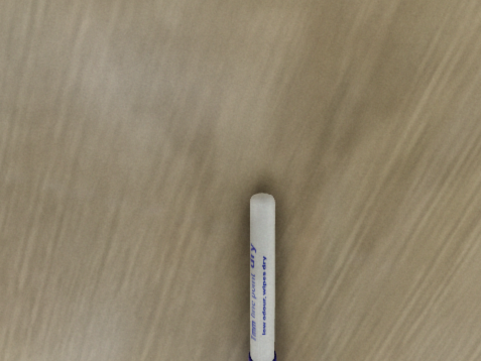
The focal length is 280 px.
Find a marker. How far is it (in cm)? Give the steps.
Pixel: (264, 355)
Edge pixels: (250, 278), (275, 278)
Size in pixels = 275 - 250 = 25 px
Physical size ≈ 1.1 cm
Distance = focal length × physical size / size in pixels = 280 × 1.1 / 25 = 12.3 cm
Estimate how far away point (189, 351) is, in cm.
13.7
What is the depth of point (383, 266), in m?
0.125
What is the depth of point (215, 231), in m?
0.122
